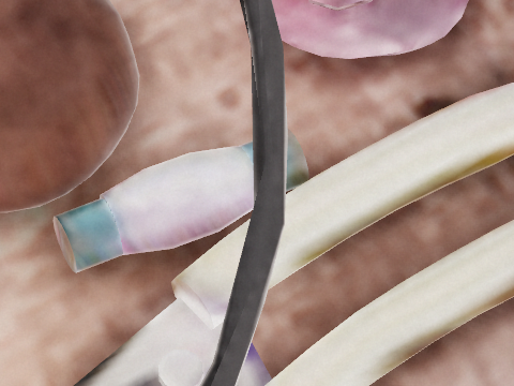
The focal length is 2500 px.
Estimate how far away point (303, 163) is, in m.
0.559
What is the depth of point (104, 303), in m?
0.557
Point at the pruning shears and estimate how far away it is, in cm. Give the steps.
Pixel: (470, 149)
Opposite edges: (373, 143), (407, 204)
Apparent span = √((407 - 373)² + (204 - 143)²) = 70 px
Physical span ≈ 1.6 cm
Distance from the camera = focal length · physical span / apparent span = 2500 · 1.6 / 70 = 57.1 cm
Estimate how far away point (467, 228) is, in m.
0.569
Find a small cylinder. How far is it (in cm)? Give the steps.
Pixel: (182, 199)
Opposite edges: (147, 168), (175, 247)
Apparent span = √((175 - 147)² + (247 - 168)²) = 84 px
Physical span ≈ 1.9 cm
Distance from the camera = focal length · physical span / apparent span = 2500 · 1.9 / 84 = 56.5 cm
